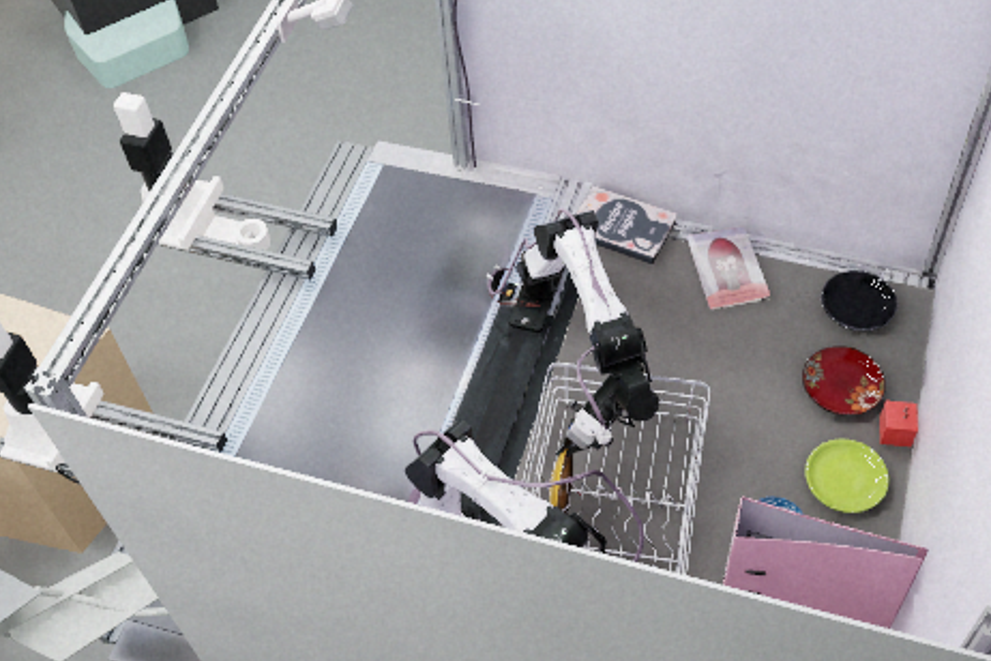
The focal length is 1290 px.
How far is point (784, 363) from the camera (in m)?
2.54
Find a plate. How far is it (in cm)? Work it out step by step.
Location: (837, 389)
Edge pixels: (815, 352), (872, 409)
Apparent span = √((872 − 815)² + (409 − 352)²) = 81 px
Actual span ≈ 15.9 cm
Depth = focal length × actual span / apparent span = 1290 × 15.9 / 81 = 253.2 cm
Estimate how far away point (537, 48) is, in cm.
256.0
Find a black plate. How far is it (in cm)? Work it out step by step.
Location: (865, 292)
Edge pixels: (821, 301), (896, 301)
Apparent span = 896 − 821 = 75 px
Actual span ≈ 15.1 cm
Depth = focal length × actual span / apparent span = 1290 × 15.1 / 75 = 259.7 cm
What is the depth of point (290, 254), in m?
2.74
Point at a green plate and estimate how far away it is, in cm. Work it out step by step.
Location: (848, 479)
Edge pixels: (807, 476), (888, 476)
Apparent span = 888 − 807 = 81 px
Actual span ≈ 14.9 cm
Depth = focal length × actual span / apparent span = 1290 × 14.9 / 81 = 237.3 cm
